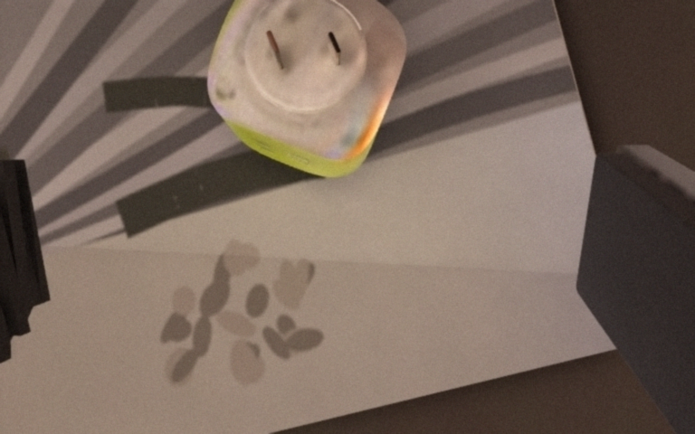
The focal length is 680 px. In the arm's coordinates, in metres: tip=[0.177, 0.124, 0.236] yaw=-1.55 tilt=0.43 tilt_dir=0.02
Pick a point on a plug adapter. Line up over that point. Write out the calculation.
Plug adapter: pixel (269, 68)
Spot straight below the gripper: (325, 241)
Gap right in the picture ~ -0.016 m
Gap up in the picture ~ 0.050 m
Picture right, in the arm's axes = (cos(yaw), sin(yaw)) = (cos(-1.55), sin(-1.55)) = (0.021, -1.000)
Picture up, in the arm's axes = (-sin(yaw), cos(yaw)) = (1.000, 0.021)
Move = gap right * picture right + gap up * picture up = -0.016 * (0.021, -1.000) + 0.050 * (1.000, 0.021) = (0.050, 0.017) m
Goal = tip + move = (0.177, 0.124) + (0.050, 0.017) = (0.227, 0.141) m
Length of the move = sqrt(0.050**2 + 0.017**2) = 0.053 m
Lined up before the move (within 0.02 m)? 0.053 >= 0.02, so no
